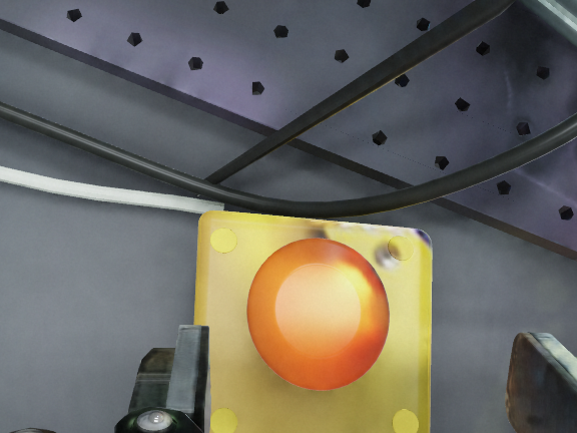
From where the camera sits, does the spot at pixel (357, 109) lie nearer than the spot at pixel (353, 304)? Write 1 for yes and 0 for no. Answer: 0
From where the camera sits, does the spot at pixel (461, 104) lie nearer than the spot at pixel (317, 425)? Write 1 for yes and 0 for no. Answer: 0
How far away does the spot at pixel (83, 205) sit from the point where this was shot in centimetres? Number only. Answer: 27.8
